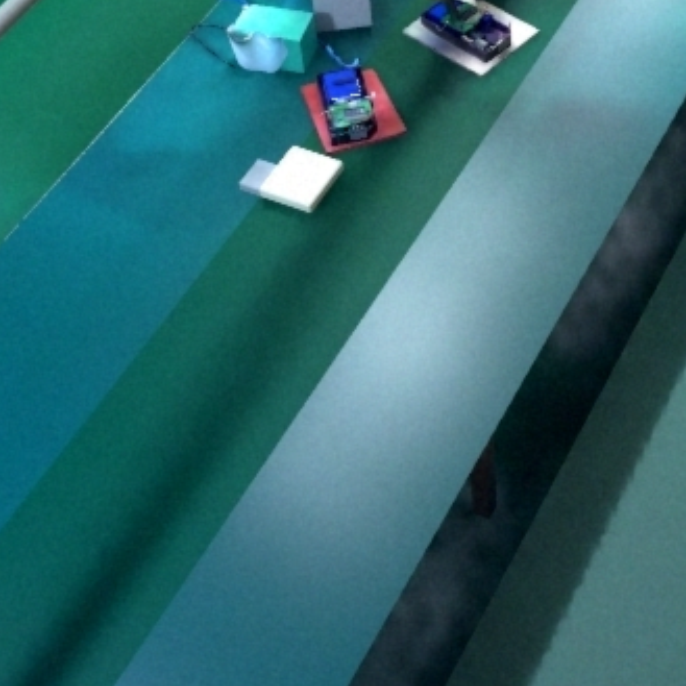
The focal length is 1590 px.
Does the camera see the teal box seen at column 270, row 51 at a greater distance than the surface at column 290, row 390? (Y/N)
Y.

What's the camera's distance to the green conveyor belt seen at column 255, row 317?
That's 3.01 metres.

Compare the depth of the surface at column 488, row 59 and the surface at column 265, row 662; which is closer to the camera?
Pretty sure it's the surface at column 265, row 662.

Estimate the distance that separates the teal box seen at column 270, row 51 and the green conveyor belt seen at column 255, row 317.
Somewhere around 0.69 metres.

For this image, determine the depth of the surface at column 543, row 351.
3.89 metres from the camera.

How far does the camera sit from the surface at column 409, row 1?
Its depth is about 3.56 metres.

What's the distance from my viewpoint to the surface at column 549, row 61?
Approximately 3.39 metres.

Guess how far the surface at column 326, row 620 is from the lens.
Roughly 2.59 metres from the viewpoint.

